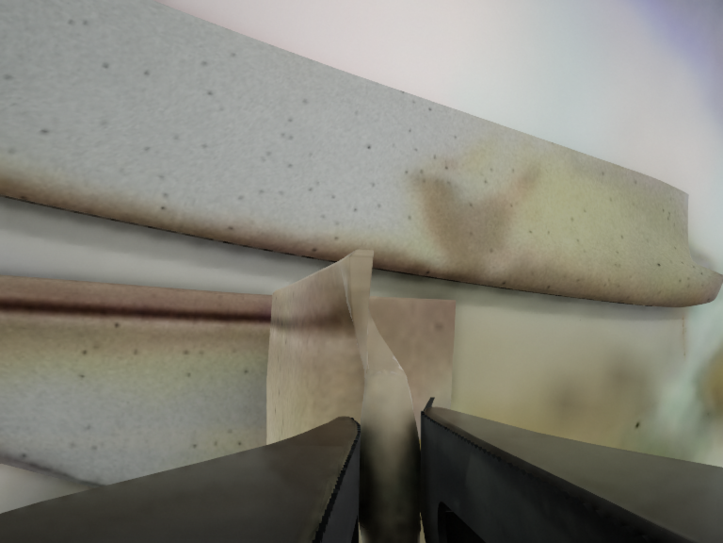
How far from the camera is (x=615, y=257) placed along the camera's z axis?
0.39m

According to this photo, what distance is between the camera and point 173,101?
0.25 m

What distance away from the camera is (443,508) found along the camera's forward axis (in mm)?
63

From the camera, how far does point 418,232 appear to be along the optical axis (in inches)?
12.00

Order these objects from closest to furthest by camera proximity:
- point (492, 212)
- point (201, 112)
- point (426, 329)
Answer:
1. point (201, 112)
2. point (426, 329)
3. point (492, 212)

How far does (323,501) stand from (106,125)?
0.25m

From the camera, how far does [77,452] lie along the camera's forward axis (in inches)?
9.46

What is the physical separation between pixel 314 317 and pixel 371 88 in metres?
0.22

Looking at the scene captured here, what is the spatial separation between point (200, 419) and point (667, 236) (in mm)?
418

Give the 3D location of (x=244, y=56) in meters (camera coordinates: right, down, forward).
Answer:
(-0.067, -0.123, 0.271)

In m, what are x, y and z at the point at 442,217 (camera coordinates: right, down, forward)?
(0.054, -0.036, 0.316)

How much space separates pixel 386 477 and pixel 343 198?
0.741 feet

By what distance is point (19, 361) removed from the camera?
0.23 metres

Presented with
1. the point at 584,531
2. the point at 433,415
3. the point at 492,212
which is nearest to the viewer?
the point at 584,531

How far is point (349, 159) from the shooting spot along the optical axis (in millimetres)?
291

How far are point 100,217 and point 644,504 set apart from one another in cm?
27.5

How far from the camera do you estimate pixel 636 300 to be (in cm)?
40.3

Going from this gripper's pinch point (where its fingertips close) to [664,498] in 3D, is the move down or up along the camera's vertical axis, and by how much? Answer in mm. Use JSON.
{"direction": "up", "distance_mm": 18}

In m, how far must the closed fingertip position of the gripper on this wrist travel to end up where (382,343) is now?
0.02

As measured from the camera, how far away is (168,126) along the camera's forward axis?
9.63 inches

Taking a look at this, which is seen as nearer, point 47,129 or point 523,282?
point 47,129

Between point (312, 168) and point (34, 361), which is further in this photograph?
point (312, 168)

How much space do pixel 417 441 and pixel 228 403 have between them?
0.22 metres

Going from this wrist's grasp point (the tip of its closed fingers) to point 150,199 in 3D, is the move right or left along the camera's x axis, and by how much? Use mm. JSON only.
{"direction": "left", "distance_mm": 111}

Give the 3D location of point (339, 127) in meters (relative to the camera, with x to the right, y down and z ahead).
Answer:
(-0.014, -0.088, 0.291)

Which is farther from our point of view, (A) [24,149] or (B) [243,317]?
(B) [243,317]

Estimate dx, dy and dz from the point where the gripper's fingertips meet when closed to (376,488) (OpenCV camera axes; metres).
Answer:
(-0.002, 0.003, -0.010)
